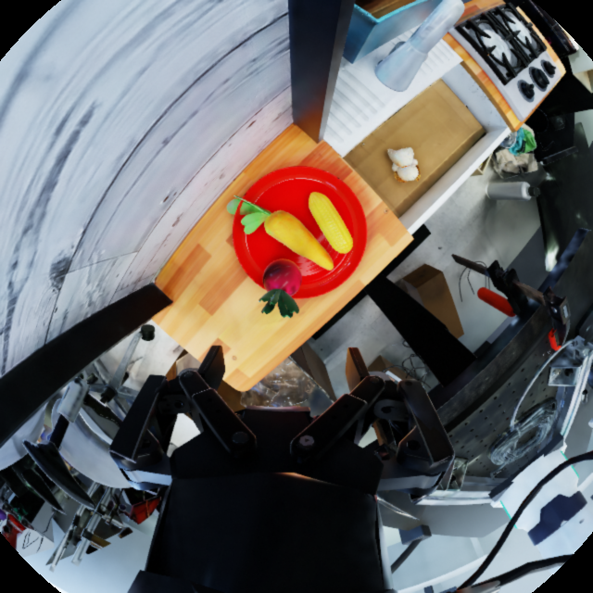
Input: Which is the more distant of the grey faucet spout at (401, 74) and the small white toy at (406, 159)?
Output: small white toy
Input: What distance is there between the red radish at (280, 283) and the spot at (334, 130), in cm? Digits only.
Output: 22.9
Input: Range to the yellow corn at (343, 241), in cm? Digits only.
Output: 32.8
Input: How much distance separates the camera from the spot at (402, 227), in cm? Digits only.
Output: 35.6
